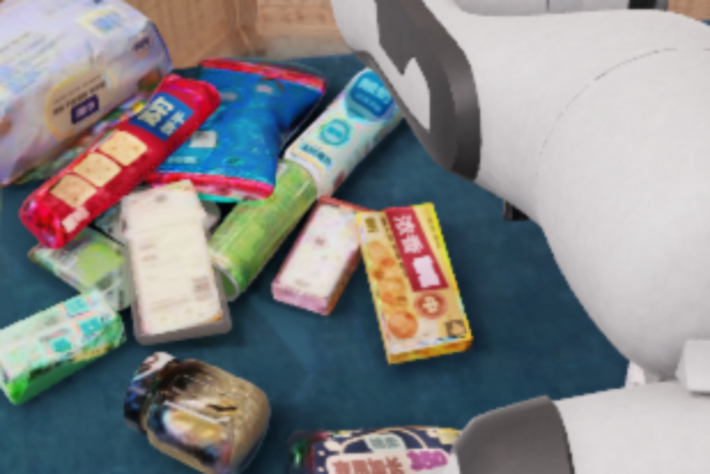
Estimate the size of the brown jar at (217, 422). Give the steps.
Actual size: about 10.9 cm
Endpoints: (149, 388), (259, 443)
Size in pixels = sqrt((259 - 149)^2 + (443 - 388)^2) = 123 px
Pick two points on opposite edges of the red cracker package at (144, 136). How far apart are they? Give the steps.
Actual size: about 23.9 cm
Endpoints: (33, 234), (208, 82)
Size in pixels = sqrt((208 - 33)^2 + (234 - 82)^2) = 232 px
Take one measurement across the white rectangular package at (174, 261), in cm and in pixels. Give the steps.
Actual size: about 8.5 cm
Endpoints: (126, 269), (211, 255)
Size in pixels = sqrt((211 - 126)^2 + (269 - 255)^2) = 86 px
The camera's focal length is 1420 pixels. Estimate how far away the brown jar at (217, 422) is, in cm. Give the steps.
Distance from the camera = focal length * actual size / size in pixels = 1420 * 10.9 / 123 = 125.8 cm
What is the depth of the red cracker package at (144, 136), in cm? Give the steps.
Distance from the camera = focal length * actual size / size in pixels = 1420 * 23.9 / 232 = 146.3 cm
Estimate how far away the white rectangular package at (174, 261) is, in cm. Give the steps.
Distance from the camera = focal length * actual size / size in pixels = 1420 * 8.5 / 86 = 140.3 cm
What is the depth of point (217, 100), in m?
1.437
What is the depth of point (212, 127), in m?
1.436
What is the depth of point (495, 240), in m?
1.410
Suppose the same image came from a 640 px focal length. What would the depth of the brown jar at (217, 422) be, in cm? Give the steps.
Distance from the camera = focal length * actual size / size in pixels = 640 * 10.9 / 123 = 56.7 cm
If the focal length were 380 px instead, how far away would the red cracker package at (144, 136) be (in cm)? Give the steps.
Distance from the camera = focal length * actual size / size in pixels = 380 * 23.9 / 232 = 39.1 cm
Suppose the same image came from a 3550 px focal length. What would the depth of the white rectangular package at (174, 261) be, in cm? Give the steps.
Distance from the camera = focal length * actual size / size in pixels = 3550 * 8.5 / 86 = 350.9 cm
